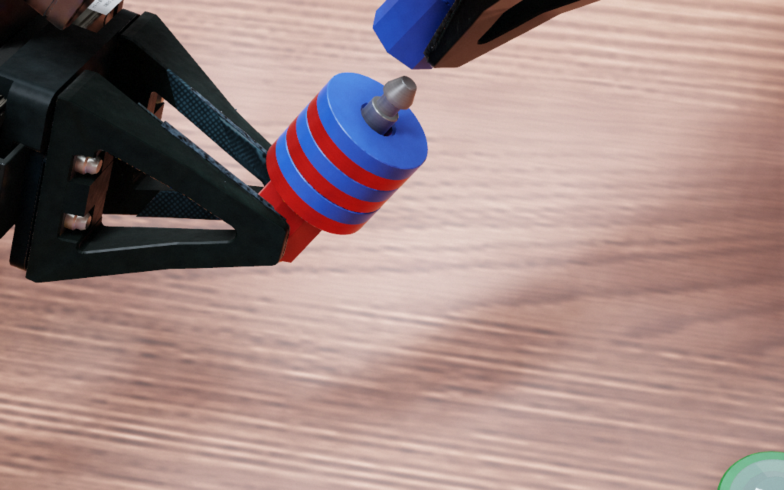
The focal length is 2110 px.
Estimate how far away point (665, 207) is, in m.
0.834
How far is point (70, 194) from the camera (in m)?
0.646
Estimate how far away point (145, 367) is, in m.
0.797
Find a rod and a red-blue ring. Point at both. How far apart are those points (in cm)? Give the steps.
Rod: at (400, 90), depth ~ 62.9 cm
Red-blue ring: at (354, 148), depth ~ 62.5 cm
Gap in the image plane ~ 2.2 cm
Depth gap = 62.9 - 62.5 = 0.4 cm
Straight-line distance = sqrt(gap in the image plane**2 + depth gap**2) = sqrt(2.2**2 + 0.4**2) = 2.2 cm
